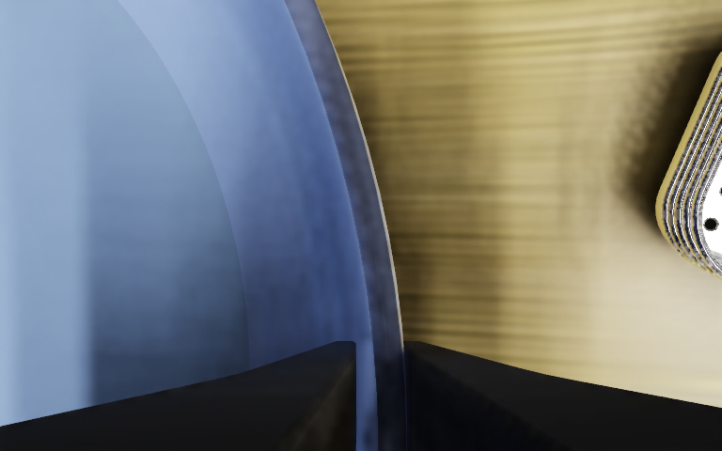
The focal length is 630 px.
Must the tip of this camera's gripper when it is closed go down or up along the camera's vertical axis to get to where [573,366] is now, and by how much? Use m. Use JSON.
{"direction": "down", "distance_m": 0.030}

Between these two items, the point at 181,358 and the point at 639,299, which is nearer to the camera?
the point at 181,358

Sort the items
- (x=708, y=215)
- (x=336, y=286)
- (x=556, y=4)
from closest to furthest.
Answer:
(x=336, y=286), (x=708, y=215), (x=556, y=4)

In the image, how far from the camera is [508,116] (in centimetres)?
22.6

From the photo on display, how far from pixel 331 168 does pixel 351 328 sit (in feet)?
0.07

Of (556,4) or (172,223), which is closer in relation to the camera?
(172,223)

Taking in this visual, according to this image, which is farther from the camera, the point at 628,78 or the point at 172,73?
the point at 628,78

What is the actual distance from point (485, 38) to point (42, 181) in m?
0.17

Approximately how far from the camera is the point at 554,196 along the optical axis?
22.3 cm

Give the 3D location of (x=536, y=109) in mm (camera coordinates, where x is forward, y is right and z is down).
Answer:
(223, 62, -41)

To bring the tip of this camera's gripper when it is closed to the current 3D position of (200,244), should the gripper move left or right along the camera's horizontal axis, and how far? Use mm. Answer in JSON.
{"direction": "left", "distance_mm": 25}

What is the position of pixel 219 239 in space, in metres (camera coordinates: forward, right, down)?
(0.091, -0.020, 0.002)

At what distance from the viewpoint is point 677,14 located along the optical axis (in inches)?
8.21

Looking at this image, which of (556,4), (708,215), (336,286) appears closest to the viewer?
(336,286)

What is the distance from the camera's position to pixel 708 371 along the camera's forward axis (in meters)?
0.21

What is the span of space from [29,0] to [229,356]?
6.3cm

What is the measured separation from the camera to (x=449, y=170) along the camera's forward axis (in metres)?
0.23

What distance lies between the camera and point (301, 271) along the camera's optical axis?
8.6 cm

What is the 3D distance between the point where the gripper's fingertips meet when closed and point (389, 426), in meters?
0.02

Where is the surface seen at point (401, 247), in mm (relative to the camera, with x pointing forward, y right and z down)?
(240, 15, 8)

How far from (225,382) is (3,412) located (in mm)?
85

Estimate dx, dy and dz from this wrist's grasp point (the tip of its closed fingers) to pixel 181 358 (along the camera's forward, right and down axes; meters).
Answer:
(0.018, -0.028, 0.000)

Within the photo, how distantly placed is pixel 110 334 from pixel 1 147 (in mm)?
35

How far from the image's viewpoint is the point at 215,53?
0.09 m

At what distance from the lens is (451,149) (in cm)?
23.3

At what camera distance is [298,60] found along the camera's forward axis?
75mm

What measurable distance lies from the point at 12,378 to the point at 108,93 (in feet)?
0.16
